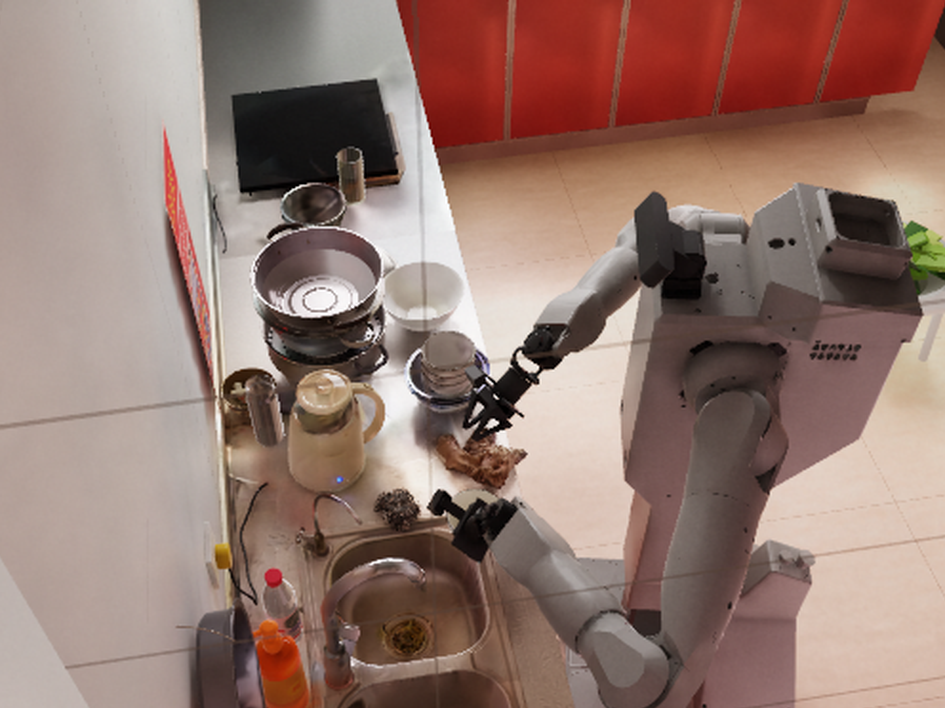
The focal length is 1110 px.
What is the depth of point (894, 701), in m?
2.845
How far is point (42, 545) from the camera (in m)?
0.897
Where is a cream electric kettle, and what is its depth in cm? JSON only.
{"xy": [334, 423], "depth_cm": 218.7}
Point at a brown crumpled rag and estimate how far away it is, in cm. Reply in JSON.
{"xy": [498, 463], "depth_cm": 230.4}
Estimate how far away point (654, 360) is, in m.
1.777
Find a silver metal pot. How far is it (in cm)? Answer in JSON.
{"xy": [332, 276], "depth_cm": 237.3}
